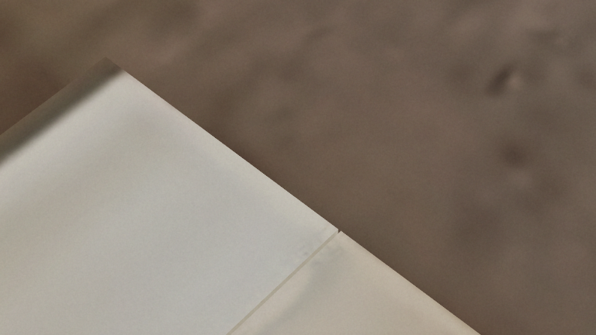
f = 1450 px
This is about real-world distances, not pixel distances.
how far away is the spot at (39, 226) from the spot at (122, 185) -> Roughly 0.021 metres.
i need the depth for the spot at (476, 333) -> Roughly 0.307 metres.
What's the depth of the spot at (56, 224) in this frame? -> Roughly 0.324 metres.
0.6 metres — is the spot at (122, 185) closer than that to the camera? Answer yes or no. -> Yes.
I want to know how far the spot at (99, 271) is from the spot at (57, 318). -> Roughly 0.015 metres.
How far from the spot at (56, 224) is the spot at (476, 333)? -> Roughly 0.096 metres.
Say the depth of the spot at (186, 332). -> Roughly 0.306 metres.
